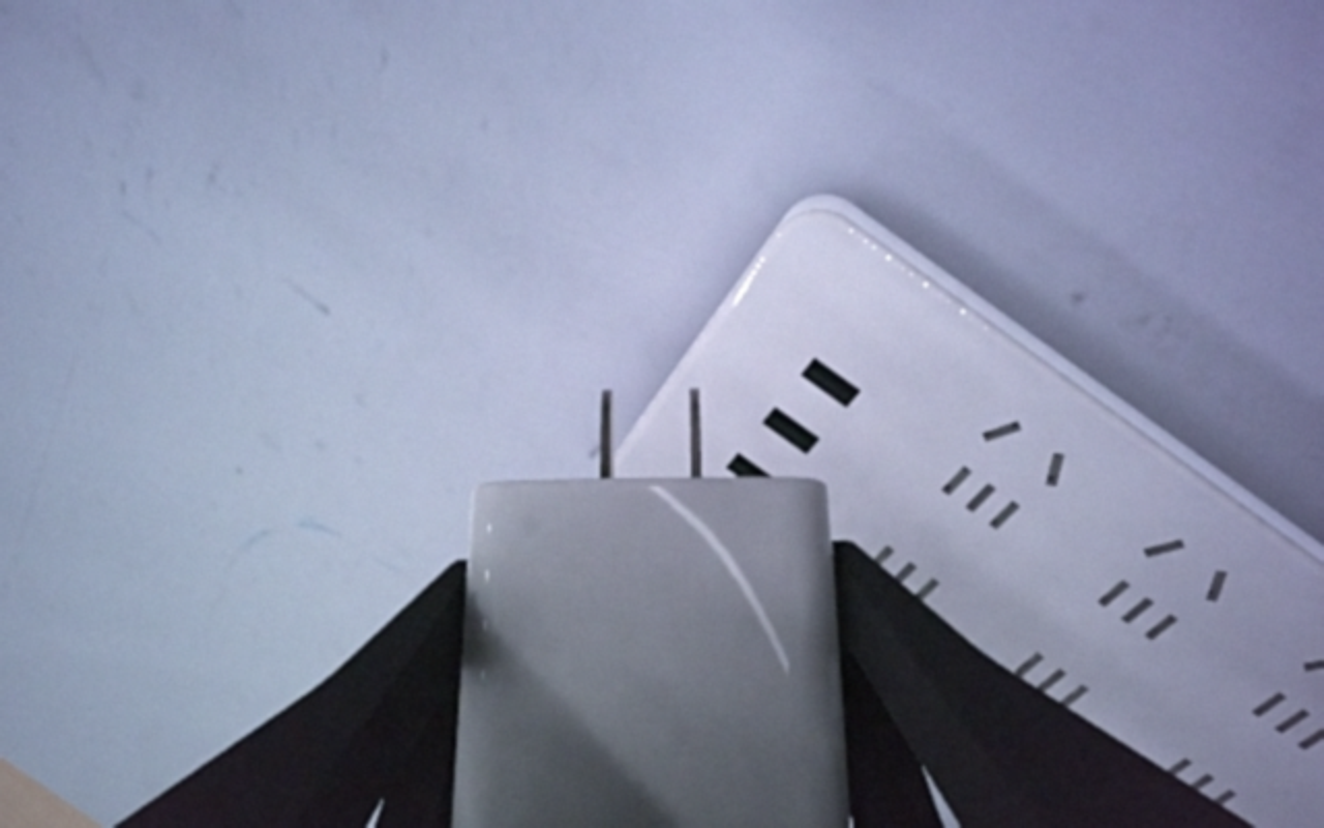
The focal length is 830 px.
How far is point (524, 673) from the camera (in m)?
0.098
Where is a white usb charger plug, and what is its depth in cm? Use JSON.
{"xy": [634, 597], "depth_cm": 9.9}
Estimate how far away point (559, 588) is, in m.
0.100
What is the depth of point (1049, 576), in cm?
18.0
